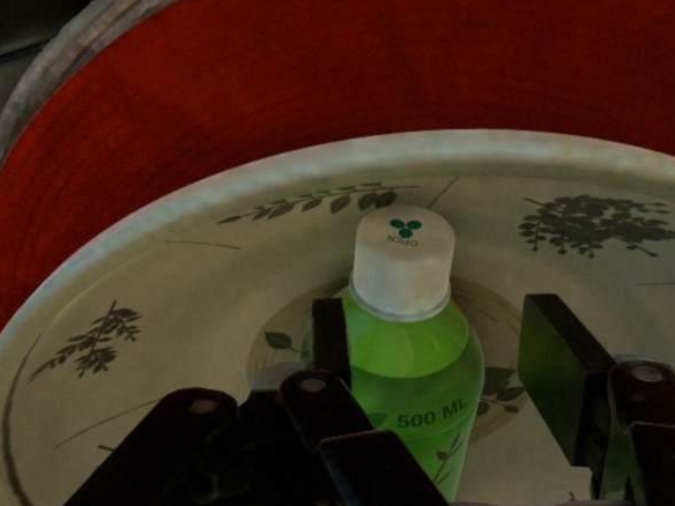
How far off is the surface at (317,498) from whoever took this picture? Depth: 10.6 centimeters.
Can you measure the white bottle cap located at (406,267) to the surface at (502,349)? 11.1 centimeters
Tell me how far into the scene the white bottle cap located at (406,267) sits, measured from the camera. About 21.3 centimeters from the camera.
